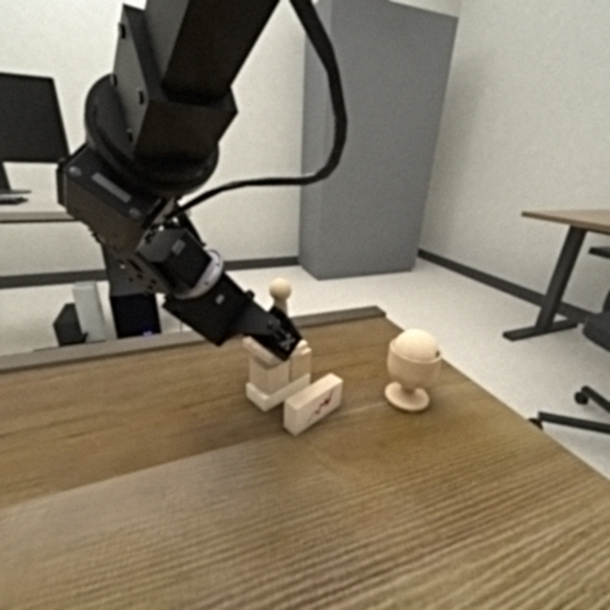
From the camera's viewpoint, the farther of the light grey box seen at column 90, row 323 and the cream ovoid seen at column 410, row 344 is the light grey box.
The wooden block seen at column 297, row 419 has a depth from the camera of 28.4 cm.
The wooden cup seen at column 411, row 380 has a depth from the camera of 30.4 cm.
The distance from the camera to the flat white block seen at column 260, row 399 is 31.5 cm.
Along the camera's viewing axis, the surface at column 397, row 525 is 22.2 cm out.
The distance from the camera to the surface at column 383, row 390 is 35.2 cm.
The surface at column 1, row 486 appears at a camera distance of 23.6 cm.
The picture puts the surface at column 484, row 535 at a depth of 21.8 cm.
